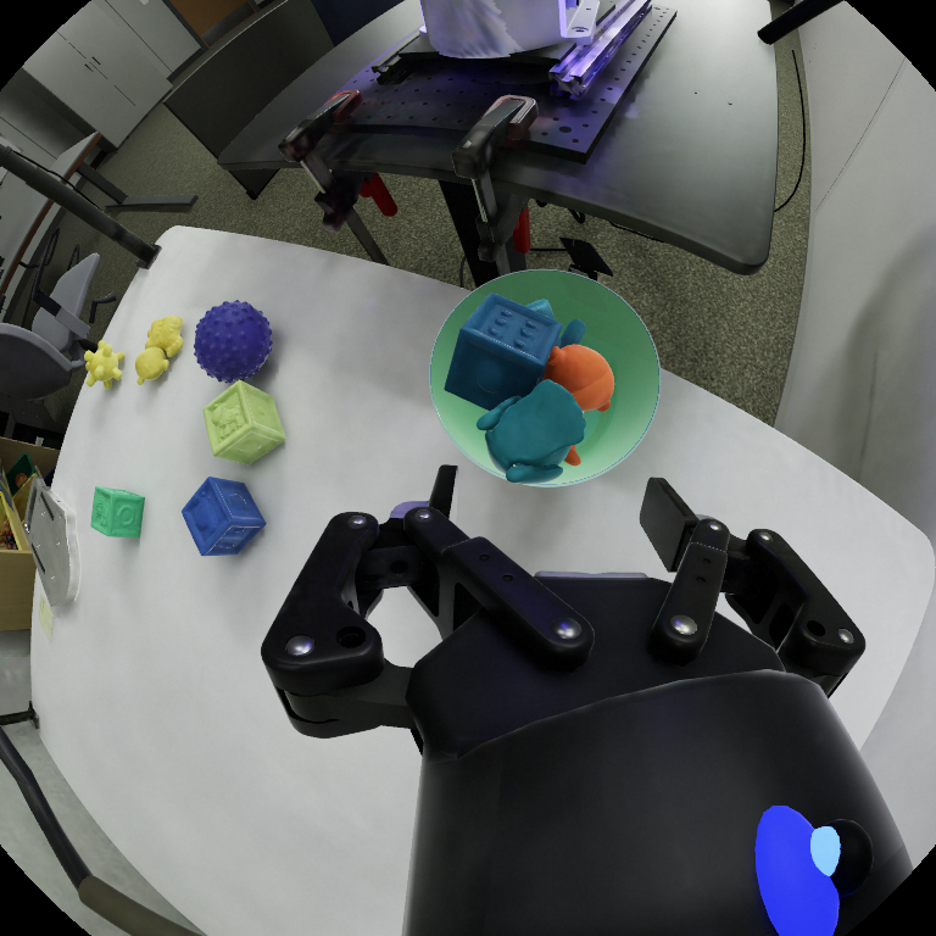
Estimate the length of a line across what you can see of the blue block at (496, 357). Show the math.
Real size ≈ 7.4 cm
Edges: (475, 404), (522, 304)
Size in the image = √((522 − 475)² + (404 − 304)²) = 110 px
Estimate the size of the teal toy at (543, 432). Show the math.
Real size ≈ 5.7 cm
Edges: (491, 459), (582, 413)
Size in the image = √((582 − 491)² + (459 − 413)²) = 102 px
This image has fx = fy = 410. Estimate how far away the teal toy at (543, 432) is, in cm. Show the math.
Distance = focal length × real size / size in the image = 410 × 5.7 / 102 = 22.9 cm
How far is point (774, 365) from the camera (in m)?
0.87
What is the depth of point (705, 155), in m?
0.23
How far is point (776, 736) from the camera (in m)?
0.03
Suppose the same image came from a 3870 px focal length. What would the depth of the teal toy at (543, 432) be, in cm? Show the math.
Distance = focal length × real size / size in the image = 3870 × 5.7 / 102 = 216.3 cm
